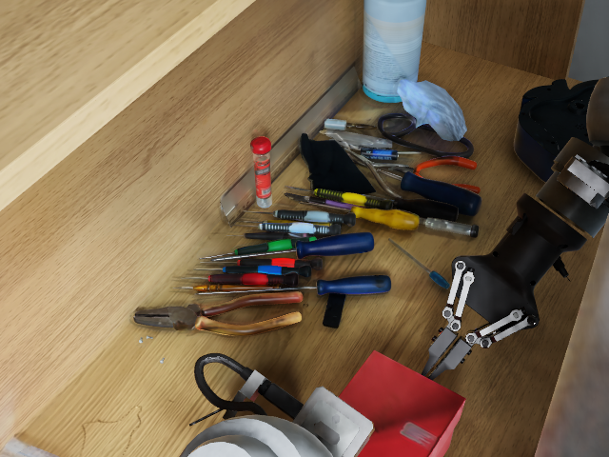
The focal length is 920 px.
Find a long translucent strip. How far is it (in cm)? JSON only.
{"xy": [348, 82], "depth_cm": 127.6}
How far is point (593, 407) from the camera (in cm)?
26.7
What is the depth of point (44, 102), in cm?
37.5
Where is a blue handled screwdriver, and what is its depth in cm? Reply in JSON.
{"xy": [335, 244], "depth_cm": 103.4}
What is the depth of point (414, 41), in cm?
120.6
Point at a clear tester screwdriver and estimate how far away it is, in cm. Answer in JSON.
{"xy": [463, 230], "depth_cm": 106.3}
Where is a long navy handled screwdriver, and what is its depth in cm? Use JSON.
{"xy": [364, 281], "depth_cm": 99.2}
